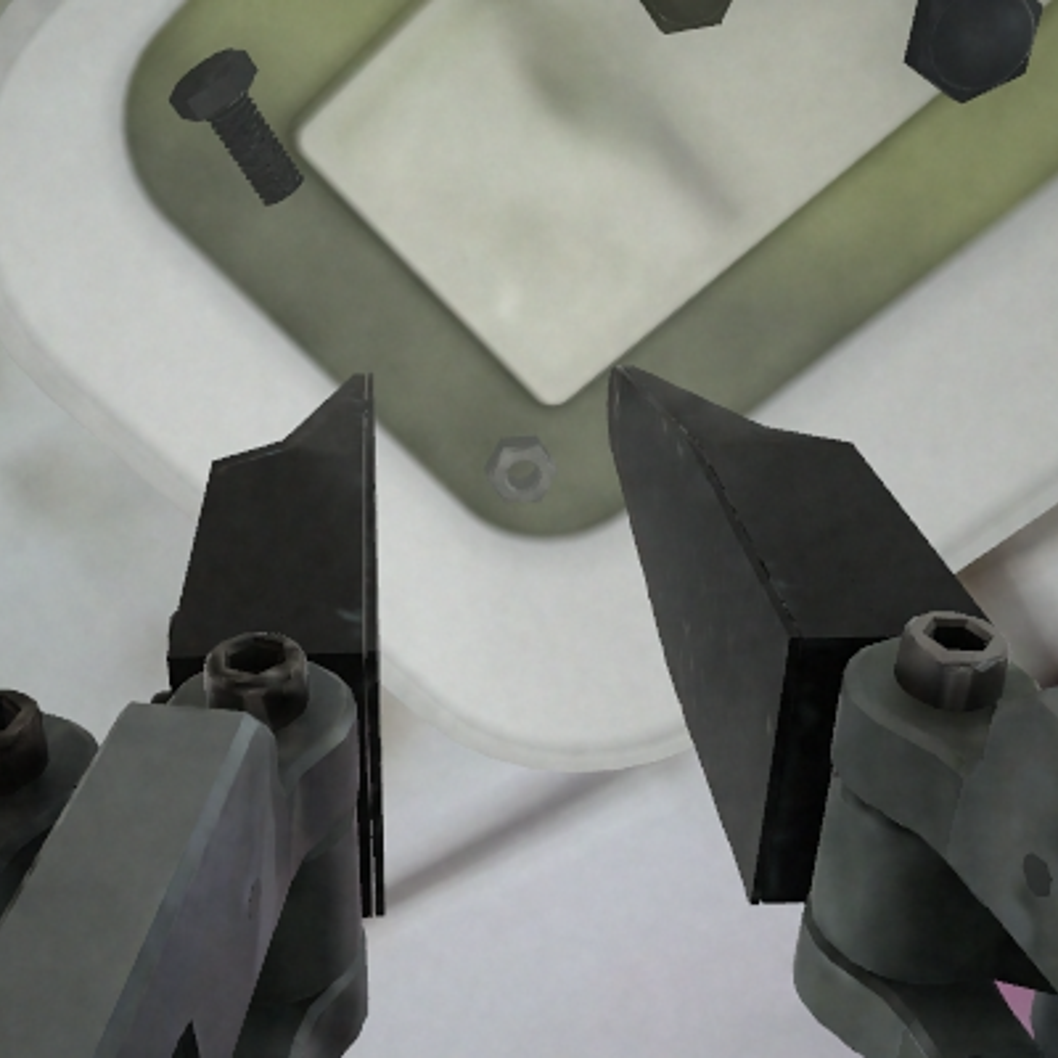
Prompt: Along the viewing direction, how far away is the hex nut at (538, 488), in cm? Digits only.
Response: 21.2

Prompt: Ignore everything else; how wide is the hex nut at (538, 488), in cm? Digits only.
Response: 1.2

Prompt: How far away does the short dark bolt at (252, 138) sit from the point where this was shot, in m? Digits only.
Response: 0.182

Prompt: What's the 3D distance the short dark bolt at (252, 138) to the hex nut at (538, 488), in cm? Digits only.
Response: 7.0

